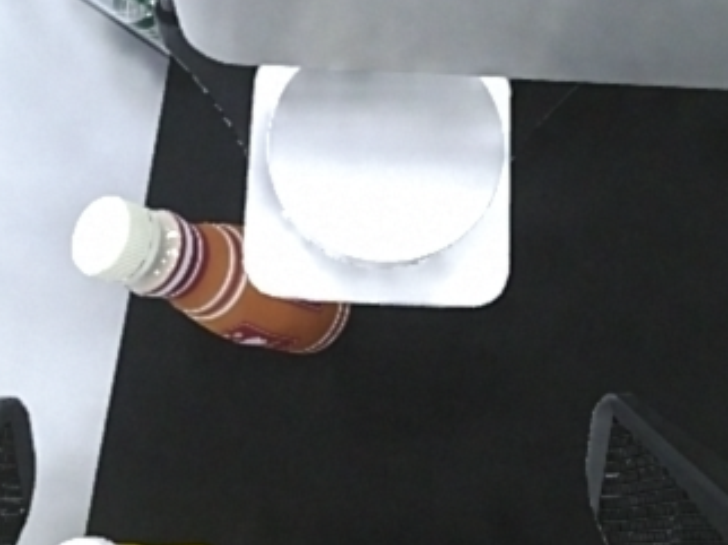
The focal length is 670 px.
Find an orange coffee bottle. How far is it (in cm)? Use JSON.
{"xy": [134, 256], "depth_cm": 26.1}
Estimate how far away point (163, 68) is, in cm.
53.7
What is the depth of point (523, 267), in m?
0.34
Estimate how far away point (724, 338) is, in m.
0.28
